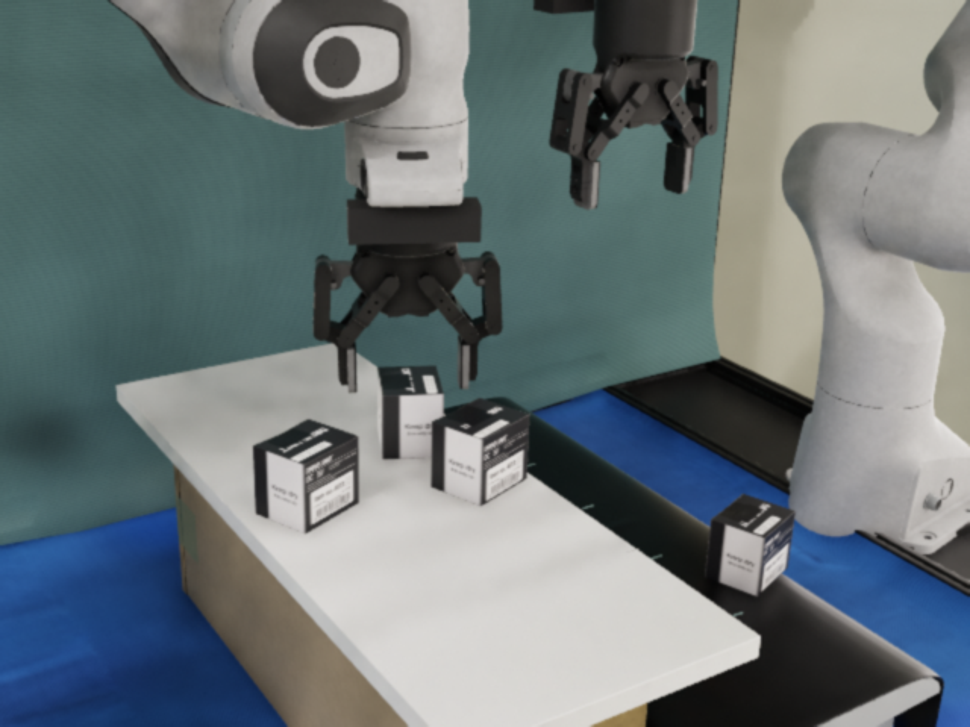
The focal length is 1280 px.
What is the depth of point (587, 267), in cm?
151.2
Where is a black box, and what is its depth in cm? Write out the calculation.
Location: (402, 405)
Edge pixels: (410, 366), (410, 458)
Size in pixels = 458 - 366 = 92 px
True size: about 7.6 cm
Distance from the camera = focal length * true size / size in pixels = 1280 * 7.6 / 92 = 105.7 cm
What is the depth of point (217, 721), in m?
0.980
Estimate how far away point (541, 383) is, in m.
1.512
